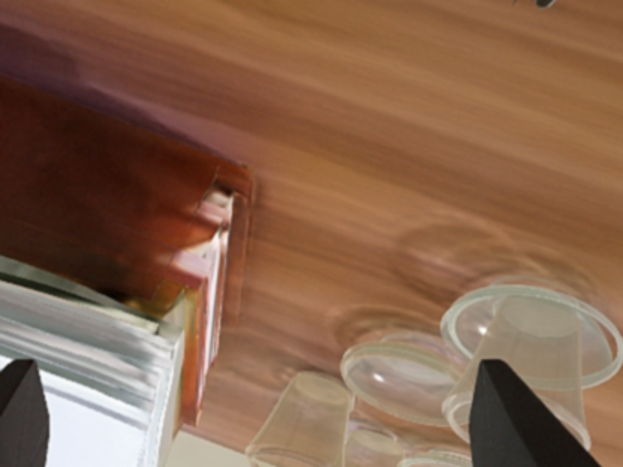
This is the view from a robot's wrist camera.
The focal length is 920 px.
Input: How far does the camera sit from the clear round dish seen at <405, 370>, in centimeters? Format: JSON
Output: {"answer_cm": 76}
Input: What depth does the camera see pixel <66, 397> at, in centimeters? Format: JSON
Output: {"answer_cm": 54}
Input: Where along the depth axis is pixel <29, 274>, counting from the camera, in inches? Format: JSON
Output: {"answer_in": 22}
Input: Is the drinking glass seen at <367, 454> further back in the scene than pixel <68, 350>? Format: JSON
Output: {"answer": true}
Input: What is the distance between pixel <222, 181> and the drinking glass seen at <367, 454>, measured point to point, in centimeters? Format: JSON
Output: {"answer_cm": 35}
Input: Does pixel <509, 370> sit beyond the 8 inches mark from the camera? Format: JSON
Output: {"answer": false}
